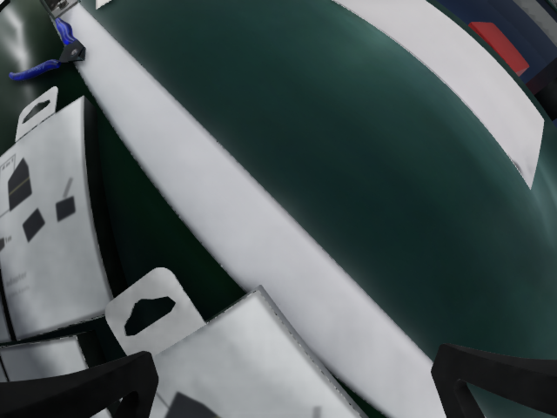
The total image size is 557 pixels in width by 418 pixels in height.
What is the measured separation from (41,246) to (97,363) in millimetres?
71

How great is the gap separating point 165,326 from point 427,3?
0.360 meters

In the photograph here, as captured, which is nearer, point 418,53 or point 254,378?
point 254,378

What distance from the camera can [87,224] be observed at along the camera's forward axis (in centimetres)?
10.2

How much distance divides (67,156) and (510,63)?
50.01 inches

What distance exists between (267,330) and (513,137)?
0.779 feet

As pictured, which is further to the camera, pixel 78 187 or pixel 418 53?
pixel 418 53

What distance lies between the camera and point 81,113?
116mm

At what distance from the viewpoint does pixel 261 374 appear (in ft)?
0.289

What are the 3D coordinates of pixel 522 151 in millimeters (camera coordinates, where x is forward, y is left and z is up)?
(145, -210, 50)

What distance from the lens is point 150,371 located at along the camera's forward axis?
6.6cm

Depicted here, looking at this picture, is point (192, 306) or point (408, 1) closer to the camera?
point (192, 306)

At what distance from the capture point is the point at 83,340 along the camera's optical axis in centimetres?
9.3

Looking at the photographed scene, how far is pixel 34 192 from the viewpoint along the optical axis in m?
0.103

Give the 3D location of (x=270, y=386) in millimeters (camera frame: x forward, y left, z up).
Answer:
(87, 3, -72)

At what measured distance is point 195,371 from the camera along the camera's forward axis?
88 mm

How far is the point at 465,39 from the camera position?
173mm
